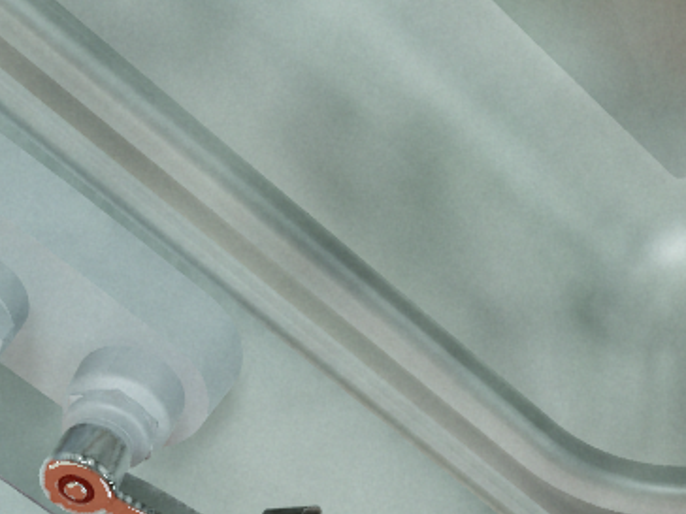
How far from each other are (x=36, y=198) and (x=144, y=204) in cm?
2.9

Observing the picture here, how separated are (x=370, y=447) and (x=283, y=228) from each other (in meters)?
0.083

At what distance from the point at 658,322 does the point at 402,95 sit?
0.394 ft

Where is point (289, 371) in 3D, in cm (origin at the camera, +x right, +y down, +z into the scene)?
(-1.6, 3.5, 39.9)

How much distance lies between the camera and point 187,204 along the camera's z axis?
0.368 metres

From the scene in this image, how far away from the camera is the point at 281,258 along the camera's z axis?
1.219 ft

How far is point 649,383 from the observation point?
0.429 meters

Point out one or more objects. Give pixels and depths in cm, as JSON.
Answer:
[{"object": "faucet handle", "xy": [83, 460], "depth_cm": 34.4}]

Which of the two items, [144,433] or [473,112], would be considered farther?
[473,112]

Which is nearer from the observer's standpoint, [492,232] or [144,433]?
[144,433]

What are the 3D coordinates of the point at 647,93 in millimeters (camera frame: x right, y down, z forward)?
(103, -56, 441)

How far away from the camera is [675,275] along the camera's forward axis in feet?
1.511

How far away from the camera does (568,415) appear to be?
15.91 inches

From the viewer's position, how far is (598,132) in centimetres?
45.2

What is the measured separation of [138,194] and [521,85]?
0.147 m

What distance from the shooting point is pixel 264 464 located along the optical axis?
423 mm

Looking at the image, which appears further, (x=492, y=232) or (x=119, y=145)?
(x=492, y=232)

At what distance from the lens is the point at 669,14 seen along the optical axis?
16.71 inches
